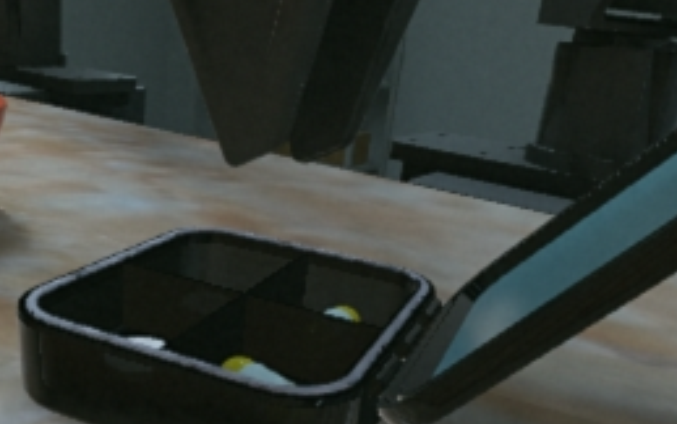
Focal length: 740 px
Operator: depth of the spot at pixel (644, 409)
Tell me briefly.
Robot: About 0.157 meters from the camera.
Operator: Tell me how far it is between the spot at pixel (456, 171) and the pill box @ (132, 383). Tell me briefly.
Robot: Estimated: 0.300 meters.
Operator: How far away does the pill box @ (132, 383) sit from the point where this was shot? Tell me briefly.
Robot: 0.114 meters.
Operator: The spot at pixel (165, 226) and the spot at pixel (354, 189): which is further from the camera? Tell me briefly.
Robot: The spot at pixel (354, 189).
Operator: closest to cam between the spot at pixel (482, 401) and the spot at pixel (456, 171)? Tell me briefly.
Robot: Closer: the spot at pixel (482, 401)
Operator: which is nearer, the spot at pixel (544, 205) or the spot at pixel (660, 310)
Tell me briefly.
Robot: The spot at pixel (660, 310), by the look of it.
